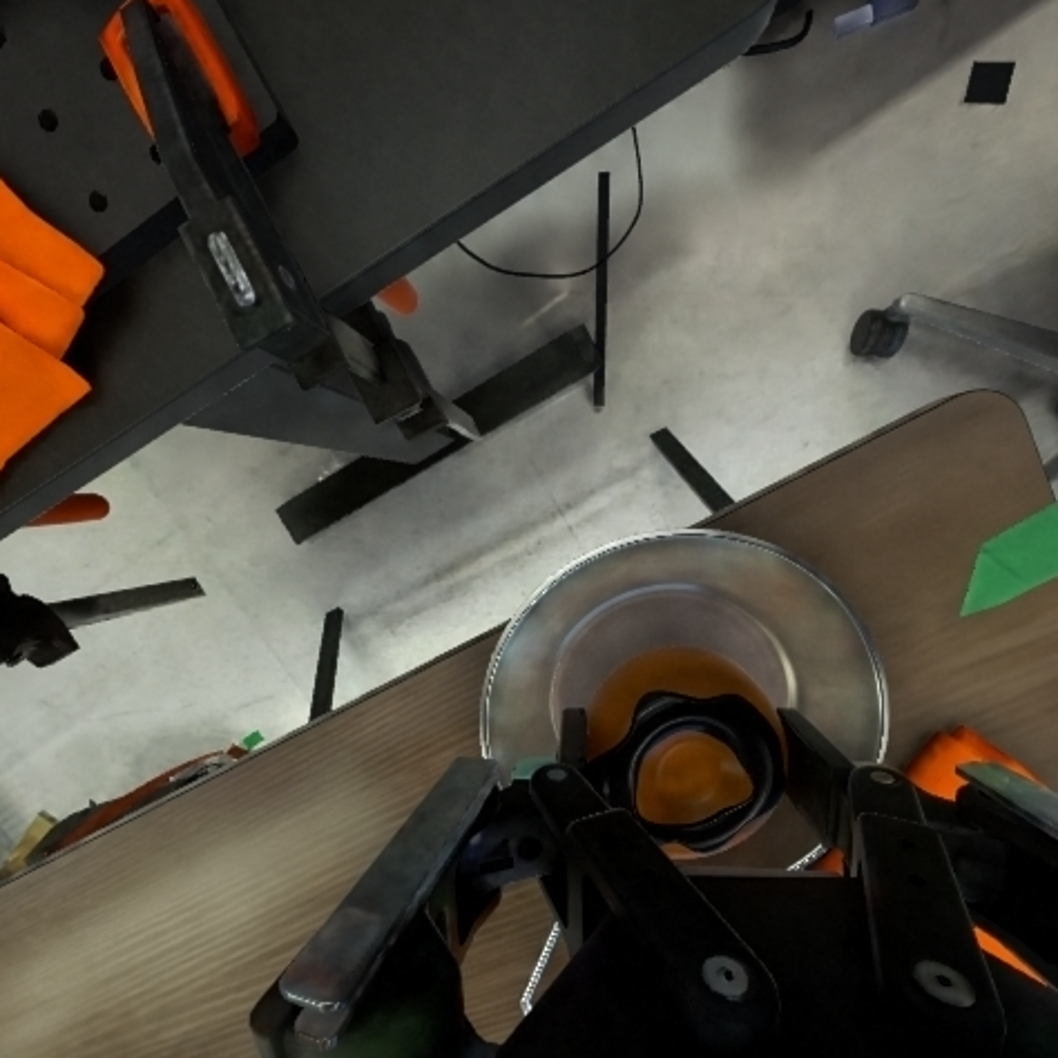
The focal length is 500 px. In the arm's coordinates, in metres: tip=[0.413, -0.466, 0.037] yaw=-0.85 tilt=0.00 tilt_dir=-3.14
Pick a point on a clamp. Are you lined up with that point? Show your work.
Clamp: pixel (184, 52)
Spot straight below the gripper: (660, 695)
Offset right in the picture ≈ -0.138 m
Offset up in the picture ≈ 0.199 m
Picture right, in the arm's axes = (cos(yaw), sin(yaw)) = (cos(-0.85), sin(-0.85)) = (0.660, -0.751)
Picture up, in the arm's axes = (-sin(yaw), cos(yaw)) = (0.751, 0.660)
Move = offset right · picture right + offset up · picture up = -0.138 · (0.660, -0.751) + 0.199 · (0.751, 0.660) = (0.058, 0.235) m
New position = tip + move = (0.413, -0.466) + (0.058, 0.235) = (0.471, -0.231) m
Length of the move = √(0.058² + 0.235²) = 0.242 m
Lined up (within 0.02 m)? 0.242 ≥ 0.02, so no
